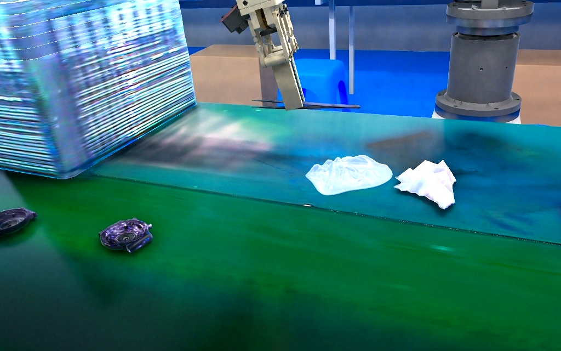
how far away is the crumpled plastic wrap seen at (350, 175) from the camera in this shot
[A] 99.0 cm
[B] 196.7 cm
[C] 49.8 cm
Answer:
C
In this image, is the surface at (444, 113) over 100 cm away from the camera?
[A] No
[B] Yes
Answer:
A
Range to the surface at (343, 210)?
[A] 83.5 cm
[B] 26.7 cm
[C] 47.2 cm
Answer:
C
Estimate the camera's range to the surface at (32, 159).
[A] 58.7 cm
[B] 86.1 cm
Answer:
A
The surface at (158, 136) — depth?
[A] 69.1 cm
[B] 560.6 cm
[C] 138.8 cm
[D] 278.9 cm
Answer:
A
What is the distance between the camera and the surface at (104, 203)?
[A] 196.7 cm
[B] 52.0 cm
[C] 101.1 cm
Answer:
B
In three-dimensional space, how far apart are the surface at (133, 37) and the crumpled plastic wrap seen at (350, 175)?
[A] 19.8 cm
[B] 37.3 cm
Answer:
B
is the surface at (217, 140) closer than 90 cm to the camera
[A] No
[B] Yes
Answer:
B
